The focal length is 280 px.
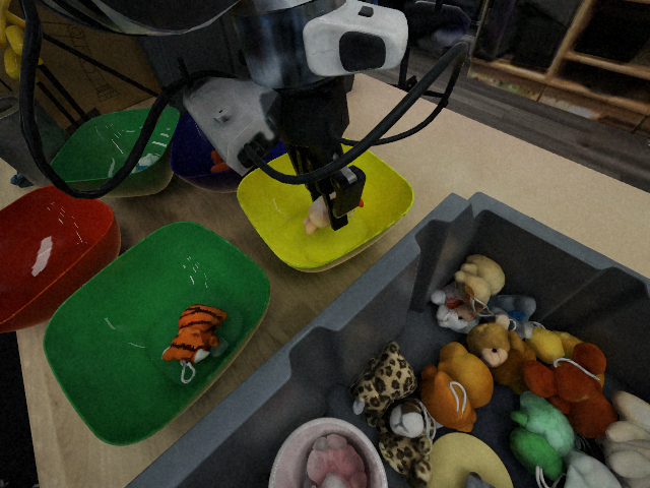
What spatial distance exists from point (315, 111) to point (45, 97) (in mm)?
744

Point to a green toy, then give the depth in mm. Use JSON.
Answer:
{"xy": [556, 433], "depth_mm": 236}

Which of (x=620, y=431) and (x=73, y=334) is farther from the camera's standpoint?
(x=73, y=334)

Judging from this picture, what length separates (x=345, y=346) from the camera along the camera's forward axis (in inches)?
7.82

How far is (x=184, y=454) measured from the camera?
142mm

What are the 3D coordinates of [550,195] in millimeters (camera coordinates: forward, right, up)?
(433, 348, 74)

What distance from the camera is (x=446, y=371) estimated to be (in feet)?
0.864

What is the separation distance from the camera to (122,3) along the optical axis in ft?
0.405

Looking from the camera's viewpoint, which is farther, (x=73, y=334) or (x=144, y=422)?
(x=73, y=334)

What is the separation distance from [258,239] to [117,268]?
0.180 meters

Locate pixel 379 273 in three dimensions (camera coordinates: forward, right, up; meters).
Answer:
(0.191, 0.037, -0.020)

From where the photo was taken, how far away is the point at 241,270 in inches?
13.62

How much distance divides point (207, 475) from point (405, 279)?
0.558 ft

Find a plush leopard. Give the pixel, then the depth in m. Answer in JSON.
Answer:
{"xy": [410, 455], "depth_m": 0.236}

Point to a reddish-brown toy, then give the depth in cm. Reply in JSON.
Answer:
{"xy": [588, 406], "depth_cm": 24.2}

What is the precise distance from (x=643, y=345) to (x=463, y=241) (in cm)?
16.4

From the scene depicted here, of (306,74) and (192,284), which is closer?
(306,74)

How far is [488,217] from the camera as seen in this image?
28.3 centimetres

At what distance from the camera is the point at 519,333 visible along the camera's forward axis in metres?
0.284

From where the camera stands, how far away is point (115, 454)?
11.48 inches
